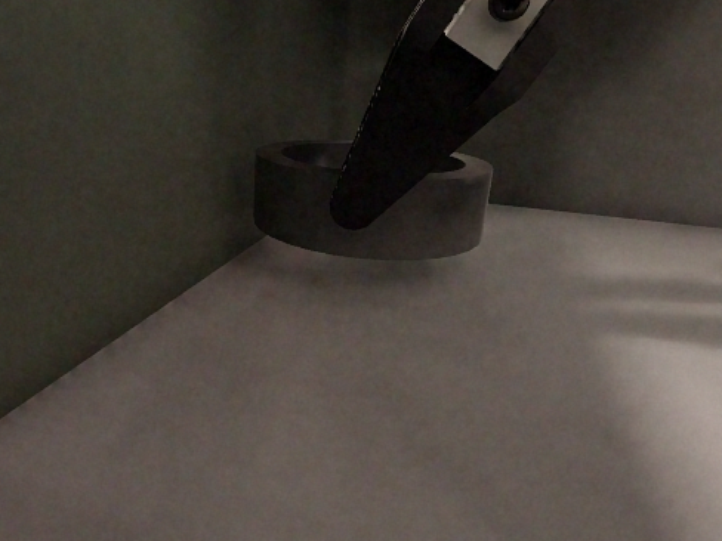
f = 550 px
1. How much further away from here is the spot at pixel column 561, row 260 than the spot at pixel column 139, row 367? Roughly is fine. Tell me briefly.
7 cm more distance.
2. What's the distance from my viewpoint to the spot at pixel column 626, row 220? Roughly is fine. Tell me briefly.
20 cm, roughly.
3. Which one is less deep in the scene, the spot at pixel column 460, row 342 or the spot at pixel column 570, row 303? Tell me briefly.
The spot at pixel column 460, row 342 is nearer the lens.
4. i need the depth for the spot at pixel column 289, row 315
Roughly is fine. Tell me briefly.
Looks like 10 cm.
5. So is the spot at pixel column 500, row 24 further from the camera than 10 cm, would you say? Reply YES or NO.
NO.
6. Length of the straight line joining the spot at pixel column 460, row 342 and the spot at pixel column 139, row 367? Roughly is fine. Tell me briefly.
About 5 cm.
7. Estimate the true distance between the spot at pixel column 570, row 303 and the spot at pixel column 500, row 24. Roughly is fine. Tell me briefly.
It comes to 6 cm.
